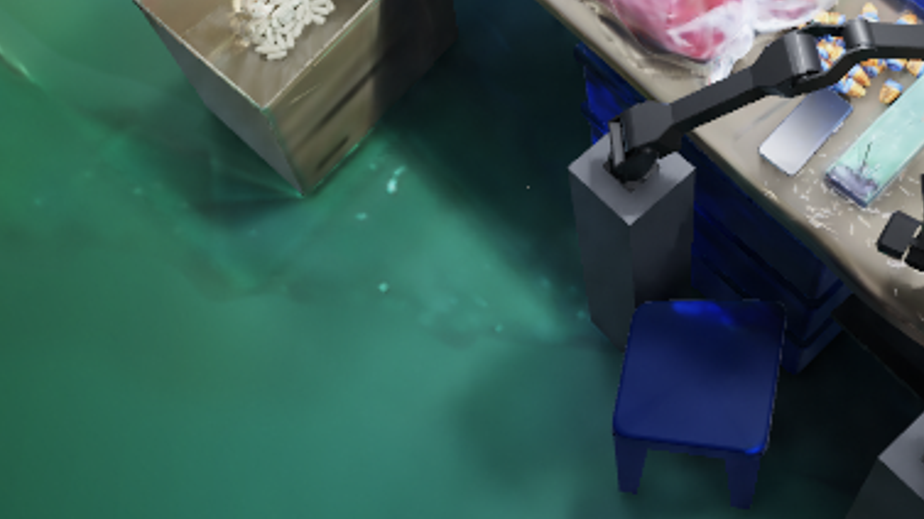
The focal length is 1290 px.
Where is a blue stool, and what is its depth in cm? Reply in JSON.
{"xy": [699, 351], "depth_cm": 216.1}
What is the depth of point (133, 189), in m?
2.935
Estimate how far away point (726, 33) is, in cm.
201.2
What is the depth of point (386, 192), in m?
2.837
